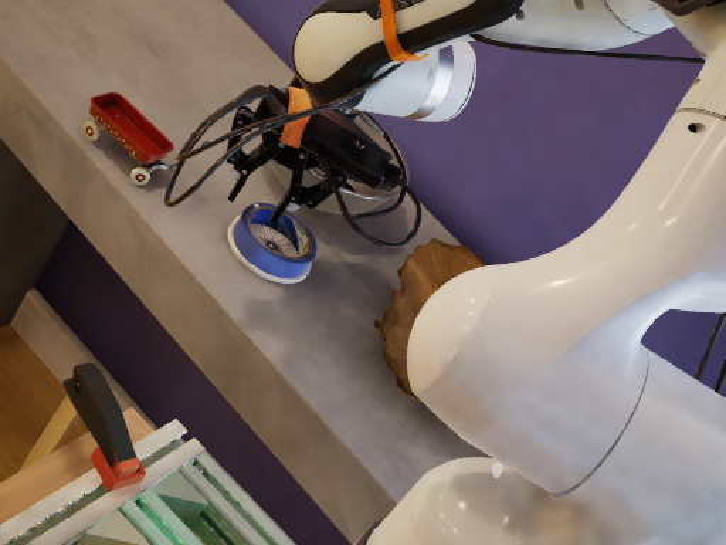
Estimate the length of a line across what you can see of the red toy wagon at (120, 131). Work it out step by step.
Actual size ~ 10.2 cm
Edge pixels: (90, 103), (159, 168)
Apparent size = sqrt((159 - 90)**2 + (168 - 103)**2) = 95 px
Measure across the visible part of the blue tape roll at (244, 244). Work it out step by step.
Actual size ~ 9.1 cm
Edge pixels: (239, 217), (308, 263)
Apparent size = sqrt((308 - 239)**2 + (263 - 217)**2) = 83 px
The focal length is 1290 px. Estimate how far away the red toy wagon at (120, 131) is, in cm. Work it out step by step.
Distance from the camera = focal length * actual size / apparent size = 1290 * 10.2 / 95 = 138.5 cm
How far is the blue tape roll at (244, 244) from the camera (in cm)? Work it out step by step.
Distance from the camera = focal length * actual size / apparent size = 1290 * 9.1 / 83 = 141.4 cm
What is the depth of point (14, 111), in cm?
146.8
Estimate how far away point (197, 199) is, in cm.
146.1
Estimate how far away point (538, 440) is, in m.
0.763
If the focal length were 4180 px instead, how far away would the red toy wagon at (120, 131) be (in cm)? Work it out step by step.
Distance from the camera = focal length * actual size / apparent size = 4180 * 10.2 / 95 = 448.8 cm
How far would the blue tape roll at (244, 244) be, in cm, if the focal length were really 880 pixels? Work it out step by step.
Distance from the camera = focal length * actual size / apparent size = 880 * 9.1 / 83 = 96.5 cm
